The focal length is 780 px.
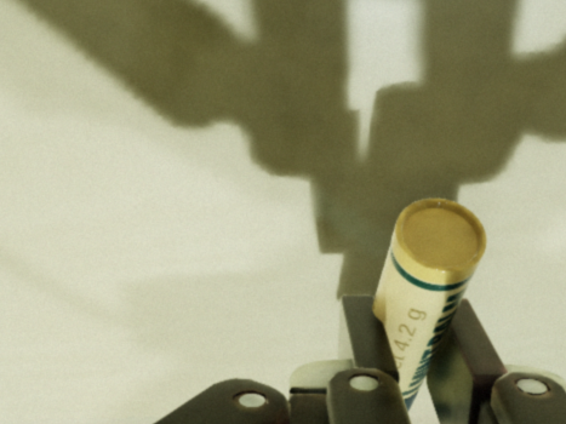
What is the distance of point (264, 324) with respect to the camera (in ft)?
0.677

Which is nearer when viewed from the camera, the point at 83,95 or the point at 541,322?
the point at 83,95

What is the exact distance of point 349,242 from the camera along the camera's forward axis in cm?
17.8

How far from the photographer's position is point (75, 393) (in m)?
0.241

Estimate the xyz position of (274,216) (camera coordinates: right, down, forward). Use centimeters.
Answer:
(-0.2, 0.1, 17.1)

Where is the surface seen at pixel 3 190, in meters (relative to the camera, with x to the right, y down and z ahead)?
(-0.060, -0.004, 0.166)

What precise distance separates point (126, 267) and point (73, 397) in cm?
7.8

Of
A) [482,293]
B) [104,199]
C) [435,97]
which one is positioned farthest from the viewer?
[482,293]

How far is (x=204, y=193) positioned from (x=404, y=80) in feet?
0.162

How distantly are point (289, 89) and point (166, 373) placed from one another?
0.118 metres

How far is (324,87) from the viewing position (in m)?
0.142

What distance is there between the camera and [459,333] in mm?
149

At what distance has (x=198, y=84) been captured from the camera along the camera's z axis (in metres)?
0.142

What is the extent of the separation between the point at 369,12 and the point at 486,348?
0.064 m

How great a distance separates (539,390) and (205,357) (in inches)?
4.64

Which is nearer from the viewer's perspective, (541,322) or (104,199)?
(104,199)

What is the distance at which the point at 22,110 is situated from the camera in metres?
0.148

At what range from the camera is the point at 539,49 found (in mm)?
135

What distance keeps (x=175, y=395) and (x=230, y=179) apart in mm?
104

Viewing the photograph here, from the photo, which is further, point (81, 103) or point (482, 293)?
point (482, 293)

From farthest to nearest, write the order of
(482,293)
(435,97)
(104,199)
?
(482,293)
(104,199)
(435,97)

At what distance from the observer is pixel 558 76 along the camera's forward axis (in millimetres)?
140

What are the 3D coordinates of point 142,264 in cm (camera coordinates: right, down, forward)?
(-3.4, 1.3, 18.6)
